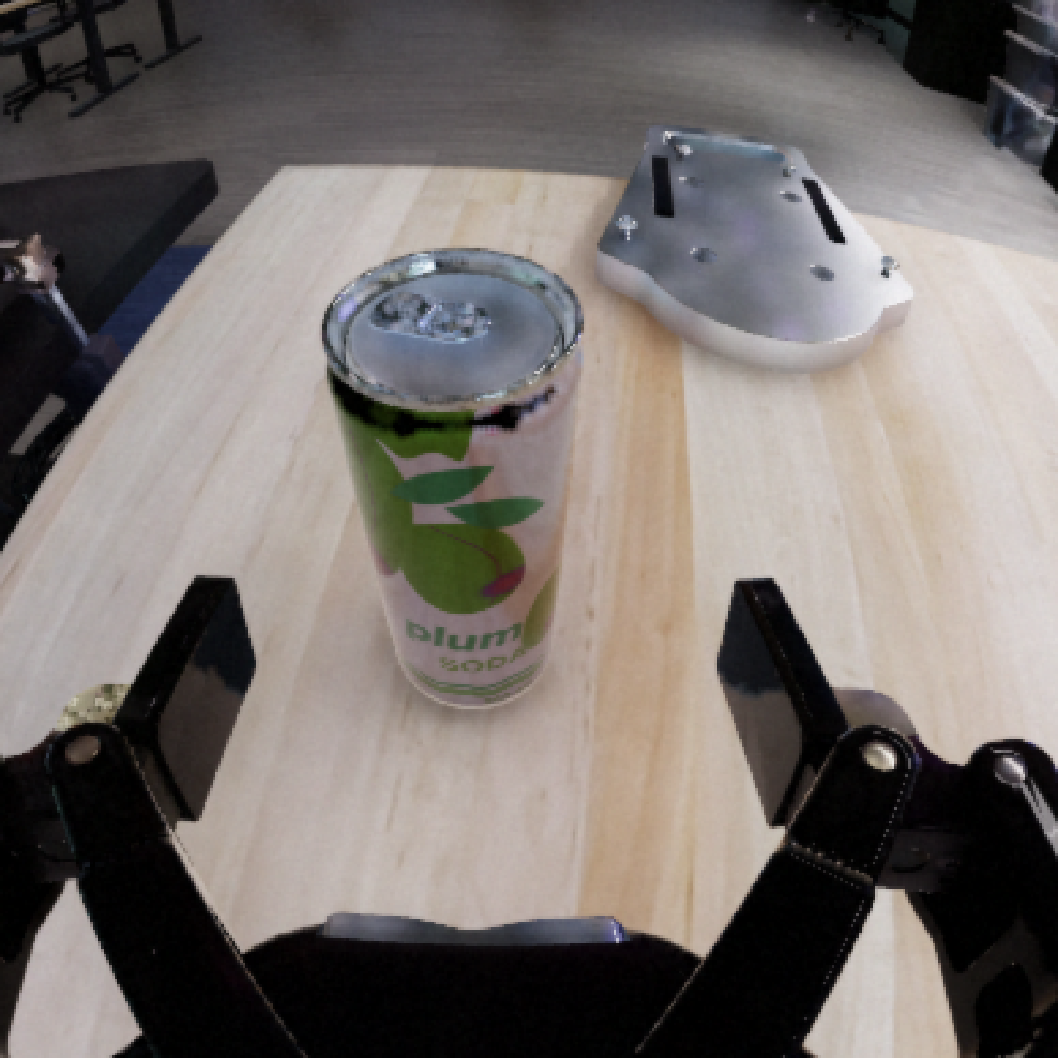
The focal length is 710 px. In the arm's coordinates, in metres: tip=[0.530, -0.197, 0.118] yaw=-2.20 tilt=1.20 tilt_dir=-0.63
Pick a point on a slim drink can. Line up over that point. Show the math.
Slim drink can: pixel (456, 347)
Spot straight below the gripper: (494, 759)
Offset right in the picture ≈ -0.005 m
Offset up in the picture ≈ 0.034 m
Picture right, in the arm's axes = (cos(yaw), sin(yaw)) = (cos(-2.20), sin(-2.20)) = (-0.589, -0.808)
Picture up, in the arm's axes = (-sin(yaw), cos(yaw)) = (0.808, -0.589)
Move = offset right × picture right + offset up × picture up = -0.005 × (-0.589, -0.808) + 0.034 × (0.808, -0.589) = (0.030, -0.016) m
Target = tip + move = (0.530, -0.197) + (0.030, -0.016) = (0.560, -0.213) m
Distance to move = √(0.030² + (-0.016)²) = 0.034 m
Already lined up (within 0.02 m)? 0.034 ≥ 0.02, so no
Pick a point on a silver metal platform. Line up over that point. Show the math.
Silver metal platform: pixel (773, 263)
Spot straight below the gripper: (494, 759)
Offset right in the picture ≈ 0.154 m
Offset up in the picture ≈ 0.257 m
Picture right, in the arm's axes = (cos(yaw), sin(yaw)) = (cos(-2.20), sin(-2.20)) = (-0.589, -0.808)
Picture up, in the arm's axes = (-sin(yaw), cos(yaw)) = (0.808, -0.589)
Move = offset right × picture right + offset up × picture up = 0.154 × (-0.589, -0.808) + 0.257 × (0.808, -0.589) = (0.117, -0.276) m
Target = tip + move = (0.530, -0.197) + (0.117, -0.276) = (0.647, -0.473) m
Distance to move = √(0.117² + (-0.276)²) = 0.300 m
Already lined up (within 0.02 m)? 0.300 ≥ 0.02, so no
